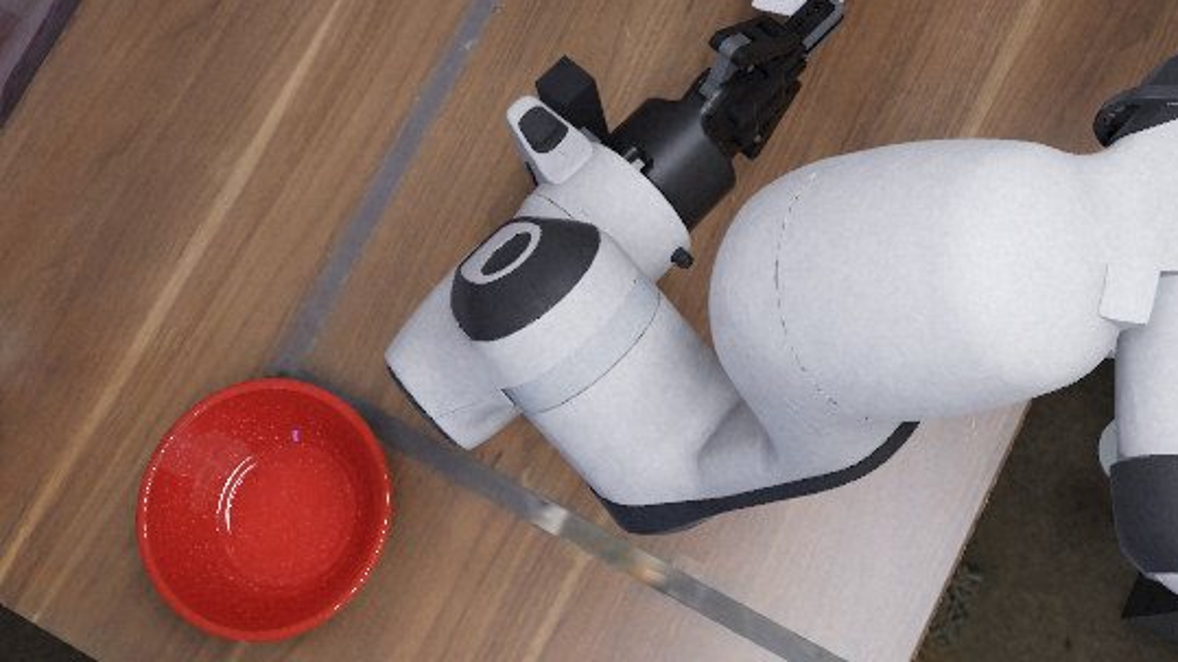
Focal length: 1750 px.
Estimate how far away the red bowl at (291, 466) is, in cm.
109.6
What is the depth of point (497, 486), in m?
1.166
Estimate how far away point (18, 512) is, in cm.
118.1
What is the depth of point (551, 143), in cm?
101.2
